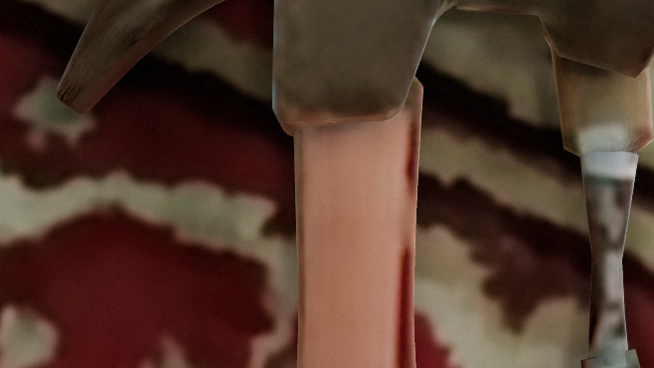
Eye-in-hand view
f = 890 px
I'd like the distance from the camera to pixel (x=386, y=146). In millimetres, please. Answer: 156 millimetres
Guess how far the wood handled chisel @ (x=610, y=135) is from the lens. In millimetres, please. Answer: 173 millimetres
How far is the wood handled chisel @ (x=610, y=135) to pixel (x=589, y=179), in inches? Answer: 0.4 inches
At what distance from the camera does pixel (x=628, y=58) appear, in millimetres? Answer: 152 millimetres
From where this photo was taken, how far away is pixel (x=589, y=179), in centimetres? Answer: 17.7 centimetres
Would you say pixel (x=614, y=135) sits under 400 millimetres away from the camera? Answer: yes
